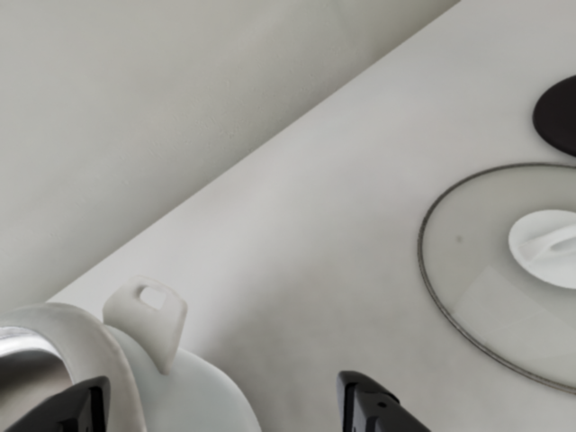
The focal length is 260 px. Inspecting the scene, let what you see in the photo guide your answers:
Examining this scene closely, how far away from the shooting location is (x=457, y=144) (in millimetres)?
299

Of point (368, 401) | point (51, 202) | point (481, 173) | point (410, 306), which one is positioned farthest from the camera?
point (51, 202)

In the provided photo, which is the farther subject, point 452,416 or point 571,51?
point 571,51

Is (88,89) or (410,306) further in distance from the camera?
(88,89)

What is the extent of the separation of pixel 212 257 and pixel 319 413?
0.207 m

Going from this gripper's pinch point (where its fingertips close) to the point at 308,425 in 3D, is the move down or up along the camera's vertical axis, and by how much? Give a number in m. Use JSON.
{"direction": "down", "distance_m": 0.132}

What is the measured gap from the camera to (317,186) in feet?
1.117

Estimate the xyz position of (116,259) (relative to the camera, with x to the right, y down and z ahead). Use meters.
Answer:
(-0.267, 0.068, 0.410)

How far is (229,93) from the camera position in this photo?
39.2 centimetres

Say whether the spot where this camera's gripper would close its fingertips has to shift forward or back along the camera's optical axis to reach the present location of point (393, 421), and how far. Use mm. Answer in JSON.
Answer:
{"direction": "back", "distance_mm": 21}

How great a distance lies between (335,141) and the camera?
1.212ft

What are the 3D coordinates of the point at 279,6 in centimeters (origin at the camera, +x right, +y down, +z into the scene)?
(-1.1, -27.9, 35.0)

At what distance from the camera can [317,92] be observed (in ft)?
1.518

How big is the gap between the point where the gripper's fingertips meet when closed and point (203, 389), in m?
0.115

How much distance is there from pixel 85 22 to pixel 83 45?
0.074 ft

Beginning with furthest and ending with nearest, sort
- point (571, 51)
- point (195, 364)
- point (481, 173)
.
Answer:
point (571, 51) > point (481, 173) > point (195, 364)

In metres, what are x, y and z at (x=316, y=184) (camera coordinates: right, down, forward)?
(0.037, -0.040, 0.342)

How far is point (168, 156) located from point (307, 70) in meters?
0.261

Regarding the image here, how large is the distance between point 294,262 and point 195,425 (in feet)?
0.609

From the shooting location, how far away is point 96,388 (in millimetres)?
62

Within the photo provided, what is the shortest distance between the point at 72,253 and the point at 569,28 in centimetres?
77.2

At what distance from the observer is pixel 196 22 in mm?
319

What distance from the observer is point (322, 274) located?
27.9cm

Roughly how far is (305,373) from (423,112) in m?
0.334

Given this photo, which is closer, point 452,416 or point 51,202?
point 452,416

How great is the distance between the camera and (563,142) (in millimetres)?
249

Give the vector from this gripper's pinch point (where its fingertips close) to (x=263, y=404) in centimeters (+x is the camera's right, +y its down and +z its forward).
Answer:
(-2.0, 12.9, 17.1)
